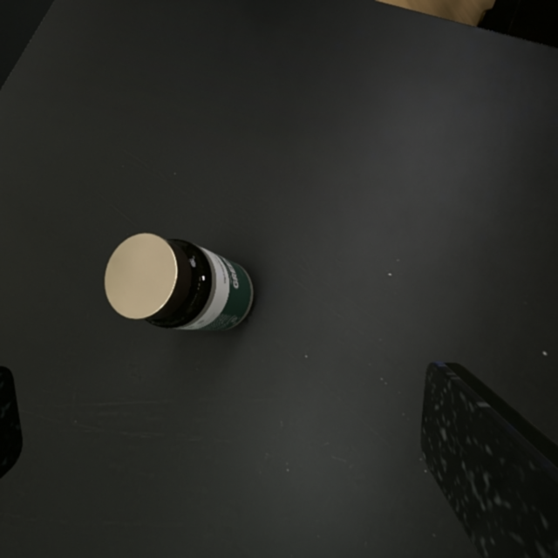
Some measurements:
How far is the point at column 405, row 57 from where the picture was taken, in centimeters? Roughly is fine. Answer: around 31 cm
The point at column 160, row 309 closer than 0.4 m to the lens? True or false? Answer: true
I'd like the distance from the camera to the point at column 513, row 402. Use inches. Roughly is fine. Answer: around 10 in
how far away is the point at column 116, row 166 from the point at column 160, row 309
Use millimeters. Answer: around 257 mm
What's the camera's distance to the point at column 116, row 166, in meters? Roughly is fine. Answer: around 0.40 m
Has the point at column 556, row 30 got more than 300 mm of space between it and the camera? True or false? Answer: true
